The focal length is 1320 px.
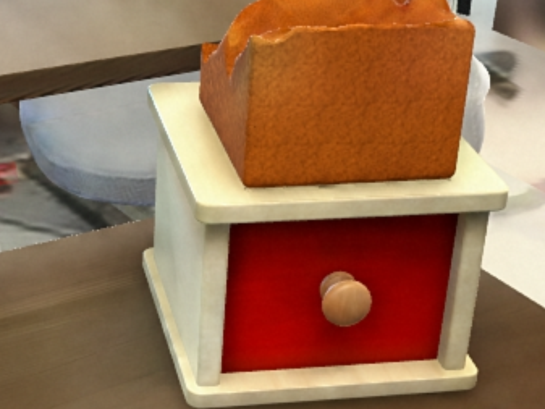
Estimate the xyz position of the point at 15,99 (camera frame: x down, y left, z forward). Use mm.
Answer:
(-54, 131, 663)

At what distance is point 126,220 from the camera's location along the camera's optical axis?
2.386 meters

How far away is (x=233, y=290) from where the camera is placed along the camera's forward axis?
2.031 ft

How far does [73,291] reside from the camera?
719 millimetres

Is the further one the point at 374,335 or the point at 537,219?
the point at 537,219

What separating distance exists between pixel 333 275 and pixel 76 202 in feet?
6.079

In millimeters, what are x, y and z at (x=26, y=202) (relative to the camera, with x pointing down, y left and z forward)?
(-3, 456, 2418)

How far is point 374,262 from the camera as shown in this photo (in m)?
0.631

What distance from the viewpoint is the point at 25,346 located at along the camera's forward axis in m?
0.665

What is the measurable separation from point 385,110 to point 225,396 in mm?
156

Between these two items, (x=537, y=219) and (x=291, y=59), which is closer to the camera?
(x=291, y=59)

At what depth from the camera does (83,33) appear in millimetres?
723

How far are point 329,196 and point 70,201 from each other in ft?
6.202

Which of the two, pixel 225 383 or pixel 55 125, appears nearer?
pixel 225 383

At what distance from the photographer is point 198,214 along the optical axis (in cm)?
58.1

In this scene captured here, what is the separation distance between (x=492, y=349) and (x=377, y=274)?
100mm

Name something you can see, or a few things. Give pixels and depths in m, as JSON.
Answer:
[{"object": "wooden box", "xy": [267, 325], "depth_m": 0.632}]

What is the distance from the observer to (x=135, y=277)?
73.9cm
